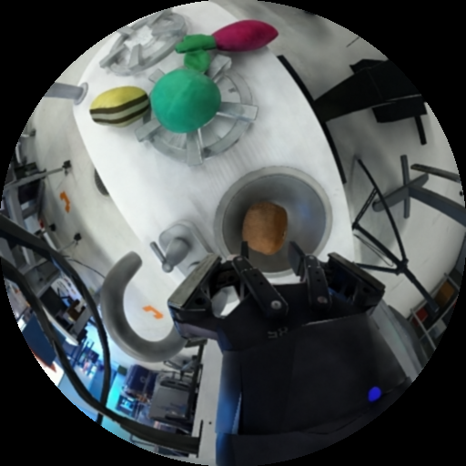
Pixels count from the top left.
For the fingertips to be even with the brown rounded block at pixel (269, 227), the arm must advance 3 cm.
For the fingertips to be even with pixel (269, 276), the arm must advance 5 cm.
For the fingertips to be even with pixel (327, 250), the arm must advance 5 cm.
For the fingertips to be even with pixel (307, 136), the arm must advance 3 cm.
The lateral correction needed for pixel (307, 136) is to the right.
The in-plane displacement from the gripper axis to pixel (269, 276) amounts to 2 cm to the right and 7 cm down.
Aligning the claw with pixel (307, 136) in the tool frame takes 5 cm to the right and 13 cm up.
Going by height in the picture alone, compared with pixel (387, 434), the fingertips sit higher.
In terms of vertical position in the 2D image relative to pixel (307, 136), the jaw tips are further down.
